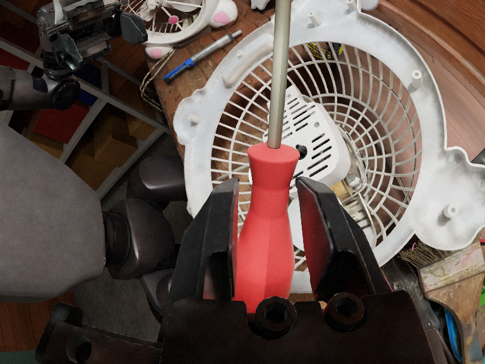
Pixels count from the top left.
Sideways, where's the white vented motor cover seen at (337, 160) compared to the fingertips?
66 millimeters to the right.
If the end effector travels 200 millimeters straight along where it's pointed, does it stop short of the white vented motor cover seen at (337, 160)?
No.
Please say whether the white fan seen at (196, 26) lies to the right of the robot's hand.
No.
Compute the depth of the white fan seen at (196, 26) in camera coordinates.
416 millimeters.
